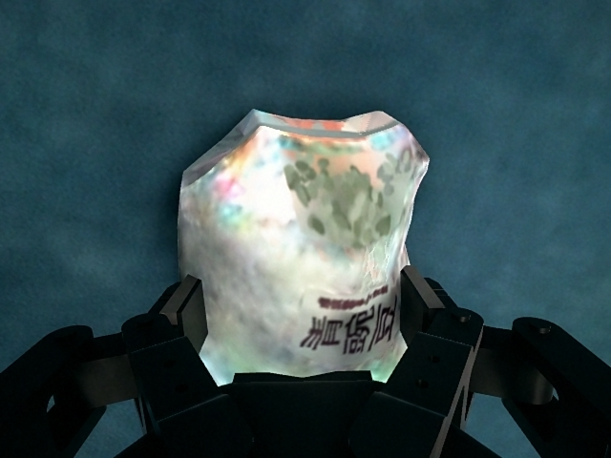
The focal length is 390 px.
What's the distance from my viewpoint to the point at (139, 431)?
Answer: 204 mm
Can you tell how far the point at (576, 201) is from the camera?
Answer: 170 mm
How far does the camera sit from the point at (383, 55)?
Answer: 153 mm
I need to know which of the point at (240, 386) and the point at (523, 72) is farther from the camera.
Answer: the point at (523, 72)
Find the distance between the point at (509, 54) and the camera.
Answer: 153 mm
